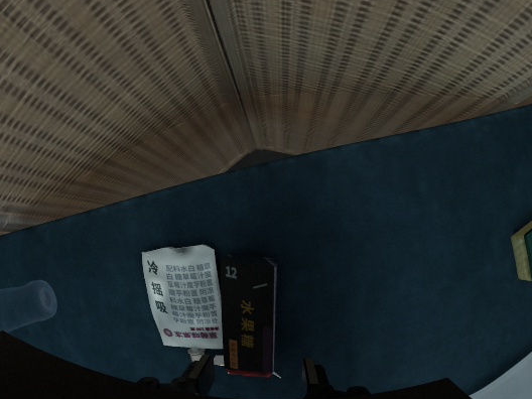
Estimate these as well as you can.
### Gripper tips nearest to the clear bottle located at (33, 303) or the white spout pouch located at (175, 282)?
Closest is the white spout pouch.

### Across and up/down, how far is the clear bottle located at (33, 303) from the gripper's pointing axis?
It's 28.9 centimetres left and 1.0 centimetres down.

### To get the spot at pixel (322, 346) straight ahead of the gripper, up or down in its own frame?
The gripper should go down.

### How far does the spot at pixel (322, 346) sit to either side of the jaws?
About 6.1 centimetres right.

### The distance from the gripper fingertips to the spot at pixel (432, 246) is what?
approx 22.8 centimetres

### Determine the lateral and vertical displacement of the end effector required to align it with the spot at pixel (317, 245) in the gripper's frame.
Go 5.4 centimetres right and 8.2 centimetres up.

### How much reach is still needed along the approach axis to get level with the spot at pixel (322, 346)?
That'd be 10.8 centimetres.

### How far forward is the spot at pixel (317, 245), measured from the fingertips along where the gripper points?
10.8 centimetres ahead.

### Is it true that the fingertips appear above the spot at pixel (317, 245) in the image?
No.

